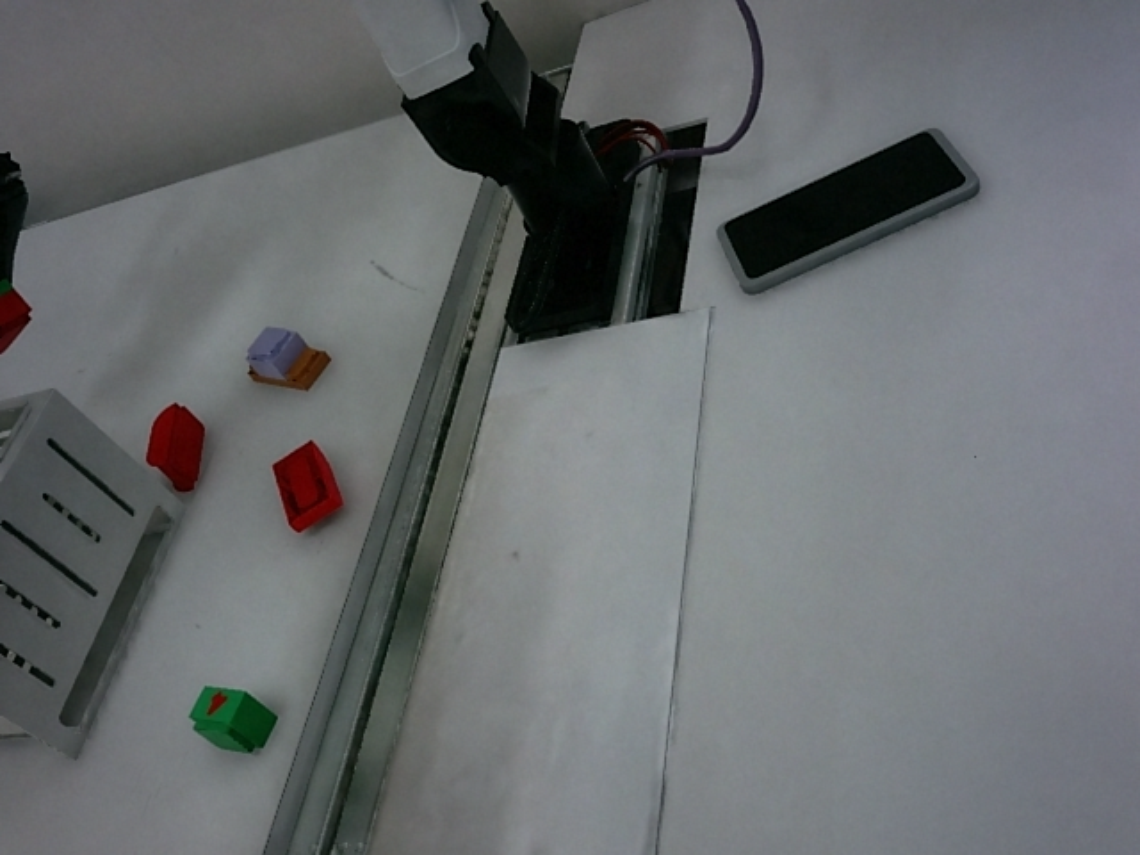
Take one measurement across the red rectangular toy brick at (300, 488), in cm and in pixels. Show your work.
Real span ≈ 3.6 cm
Endpoints: (281, 498), (332, 473)
Span in the image = √((332 − 281)² + (498 − 473)²) = 57 px
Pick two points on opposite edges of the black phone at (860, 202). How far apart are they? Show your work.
Real span ≈ 15.2 cm
Endpoints: (728, 262), (963, 157)
Span in the image = √((963 − 728)² + (262 − 157)²) = 257 px
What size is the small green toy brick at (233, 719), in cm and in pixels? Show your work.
Real span ≈ 4.4 cm
Endpoints: (196, 701), (268, 737)
Span in the image = √((268 − 196)² + (737 − 701)²) = 80 px
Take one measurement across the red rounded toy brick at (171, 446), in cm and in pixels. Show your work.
Real span ≈ 3.6 cm
Endpoints: (149, 443), (200, 450)
Span in the image = √((200 − 149)² + (450 − 443)²) = 51 px
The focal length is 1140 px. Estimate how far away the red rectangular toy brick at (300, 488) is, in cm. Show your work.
Depth = focal length × real span ÷ span in the image = 1140 × 3.6 ÷ 57 = 72.0 cm
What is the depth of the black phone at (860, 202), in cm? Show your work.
Depth = focal length × real span ÷ span in the image = 1140 × 15.2 ÷ 257 = 67.4 cm
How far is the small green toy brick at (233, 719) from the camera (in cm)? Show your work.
Depth = focal length × real span ÷ span in the image = 1140 × 4.4 ÷ 80 = 62.7 cm
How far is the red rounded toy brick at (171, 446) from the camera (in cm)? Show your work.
Depth = focal length × real span ÷ span in the image = 1140 × 3.6 ÷ 51 = 80.5 cm
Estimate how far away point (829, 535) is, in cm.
56.2
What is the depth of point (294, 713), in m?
0.64
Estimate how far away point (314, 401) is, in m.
0.82
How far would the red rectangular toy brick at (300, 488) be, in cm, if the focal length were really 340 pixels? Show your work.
Depth = focal length × real span ÷ span in the image = 340 × 3.6 ÷ 57 = 21.5 cm
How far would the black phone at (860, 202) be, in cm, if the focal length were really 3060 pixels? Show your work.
Depth = focal length × real span ÷ span in the image = 3060 × 15.2 ÷ 257 = 181.0 cm
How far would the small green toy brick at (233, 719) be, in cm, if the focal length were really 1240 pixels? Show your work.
Depth = focal length × real span ÷ span in the image = 1240 × 4.4 ÷ 80 = 68.2 cm
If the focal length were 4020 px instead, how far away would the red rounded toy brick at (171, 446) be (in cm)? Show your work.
Depth = focal length × real span ÷ span in the image = 4020 × 3.6 ÷ 51 = 283.8 cm
